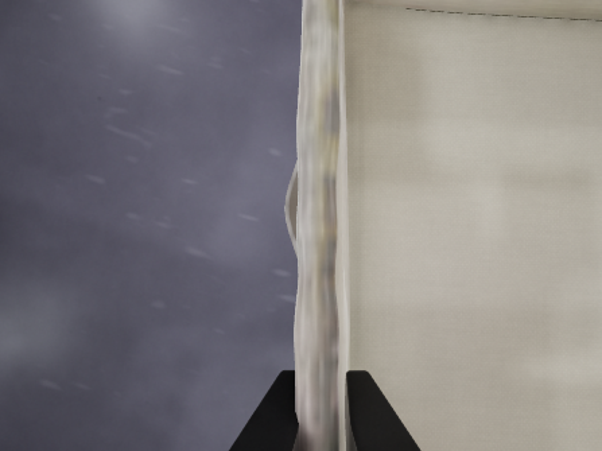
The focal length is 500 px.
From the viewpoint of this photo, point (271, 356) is 109 centimetres away.
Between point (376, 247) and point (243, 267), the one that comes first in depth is point (376, 247).
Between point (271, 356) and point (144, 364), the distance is 28 centimetres.
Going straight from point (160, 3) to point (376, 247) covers 119 centimetres.
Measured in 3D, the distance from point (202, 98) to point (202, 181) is 19 centimetres.
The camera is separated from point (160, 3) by 120 centimetres.
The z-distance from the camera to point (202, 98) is 117 centimetres.
